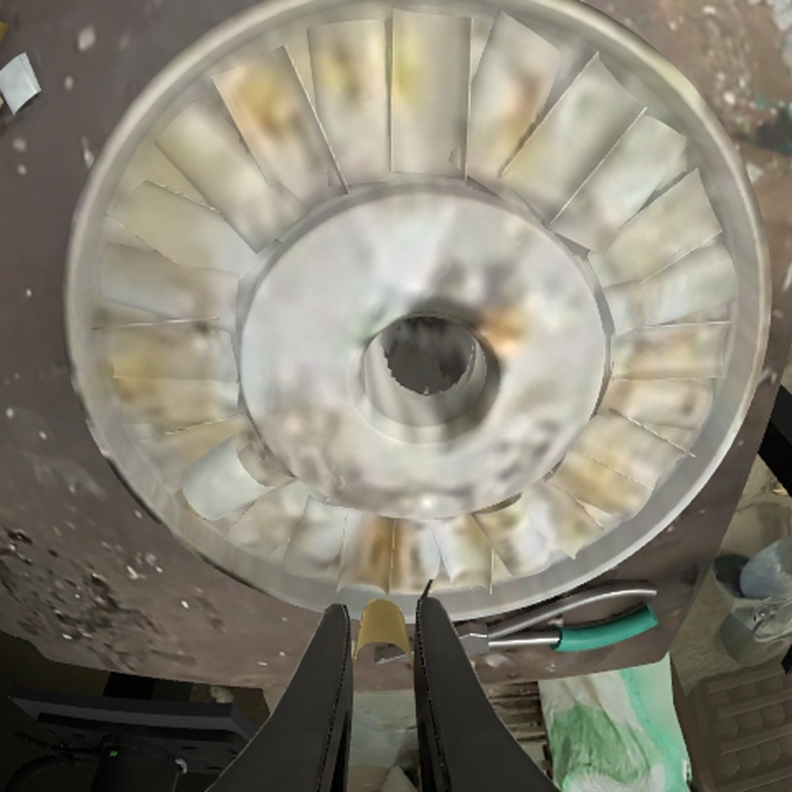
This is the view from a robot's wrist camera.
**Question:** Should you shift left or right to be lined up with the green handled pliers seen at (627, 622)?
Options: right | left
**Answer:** right

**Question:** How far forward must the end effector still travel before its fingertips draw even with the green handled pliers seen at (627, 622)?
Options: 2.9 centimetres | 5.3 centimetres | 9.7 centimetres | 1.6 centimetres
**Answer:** 9.7 centimetres

